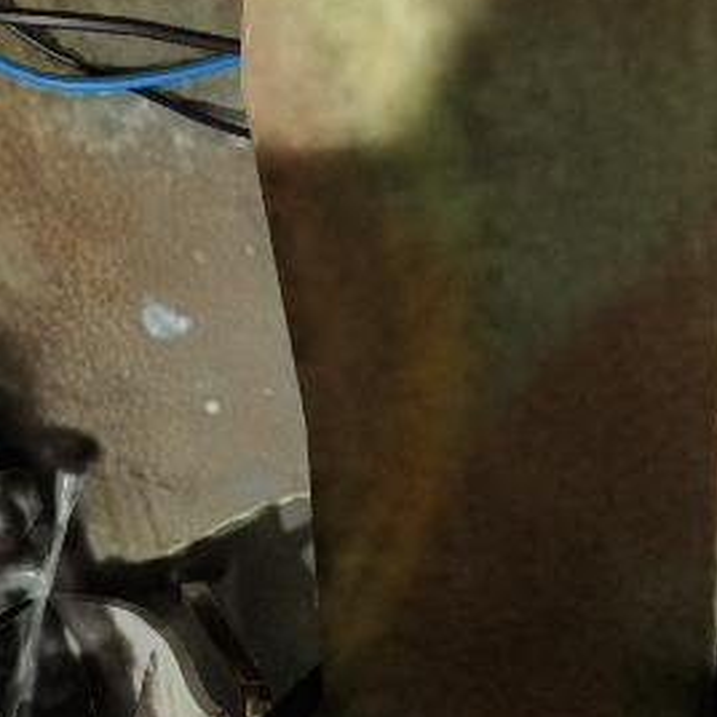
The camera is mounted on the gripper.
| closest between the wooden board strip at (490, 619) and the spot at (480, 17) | spot at (480, 17) |
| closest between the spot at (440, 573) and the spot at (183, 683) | spot at (440, 573) |
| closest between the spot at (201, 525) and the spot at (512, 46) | spot at (512, 46) |
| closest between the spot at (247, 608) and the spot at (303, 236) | spot at (303, 236) |
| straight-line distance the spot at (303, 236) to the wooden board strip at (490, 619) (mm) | 45 |
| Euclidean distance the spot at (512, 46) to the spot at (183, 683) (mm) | 220 |
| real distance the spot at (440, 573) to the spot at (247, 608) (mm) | 230 |
